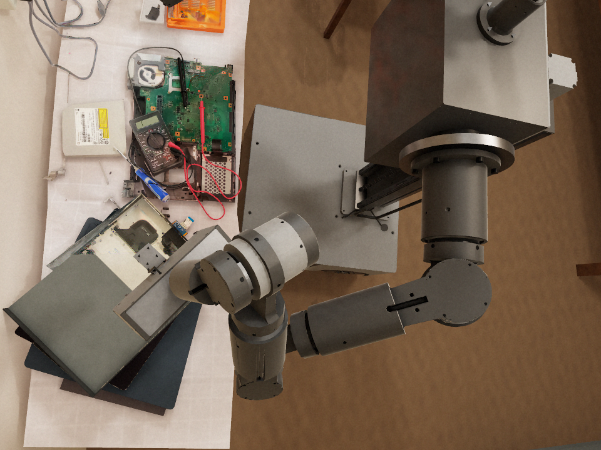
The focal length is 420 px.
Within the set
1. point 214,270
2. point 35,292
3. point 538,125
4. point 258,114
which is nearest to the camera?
point 214,270

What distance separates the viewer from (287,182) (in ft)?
4.774

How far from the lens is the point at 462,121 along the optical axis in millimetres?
603

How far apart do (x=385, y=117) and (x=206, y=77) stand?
47.3 cm

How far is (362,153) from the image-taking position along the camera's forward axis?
61.30 inches

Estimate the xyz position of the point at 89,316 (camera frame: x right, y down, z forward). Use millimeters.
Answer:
(-400, 174, 776)

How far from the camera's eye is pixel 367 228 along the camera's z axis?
1.512 m

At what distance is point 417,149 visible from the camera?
617 mm

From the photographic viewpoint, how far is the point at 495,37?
59.4cm

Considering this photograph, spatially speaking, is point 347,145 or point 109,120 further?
point 347,145

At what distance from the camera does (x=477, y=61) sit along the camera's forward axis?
0.587 m

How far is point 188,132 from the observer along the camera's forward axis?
94.5 centimetres

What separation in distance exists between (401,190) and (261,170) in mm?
489

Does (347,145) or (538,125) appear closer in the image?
(538,125)

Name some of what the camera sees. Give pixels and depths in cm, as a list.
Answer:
- light grey optical drive (87, 127): 89.1 cm
- green laptop motherboard (208, 87): 97.3 cm
- silver perforated drive cage (220, 175): 95.1 cm
- blue screwdriver (154, 184): 89.7 cm
- orange tool tray (178, 17): 99.8 cm
- laptop component (161, 66): 95.2 cm

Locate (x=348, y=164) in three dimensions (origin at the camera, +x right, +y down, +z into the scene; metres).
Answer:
(0.175, -0.221, 1.533)

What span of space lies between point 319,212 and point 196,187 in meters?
0.613

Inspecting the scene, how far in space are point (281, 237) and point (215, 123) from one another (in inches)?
25.91
